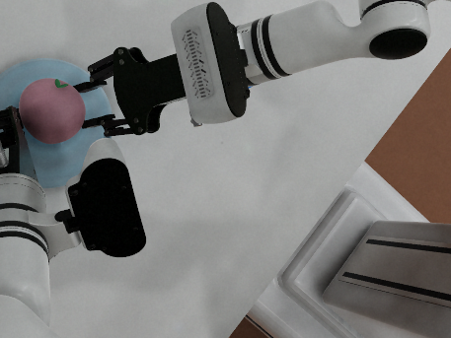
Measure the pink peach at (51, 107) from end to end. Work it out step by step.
Actual span ~ 6.7 cm
Edges: (37, 79), (67, 139)
Span in pixels = sqrt((67 - 37)**2 + (139 - 79)**2) = 67 px
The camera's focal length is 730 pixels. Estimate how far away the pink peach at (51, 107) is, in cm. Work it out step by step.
Distance = focal length * actual span / span in pixels = 730 * 6.7 / 67 = 73.0 cm
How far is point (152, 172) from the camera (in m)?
0.87
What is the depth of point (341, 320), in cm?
138.0
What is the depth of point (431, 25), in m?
1.02
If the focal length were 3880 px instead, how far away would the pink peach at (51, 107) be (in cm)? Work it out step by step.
Distance = focal length * actual span / span in pixels = 3880 * 6.7 / 67 = 388.0 cm
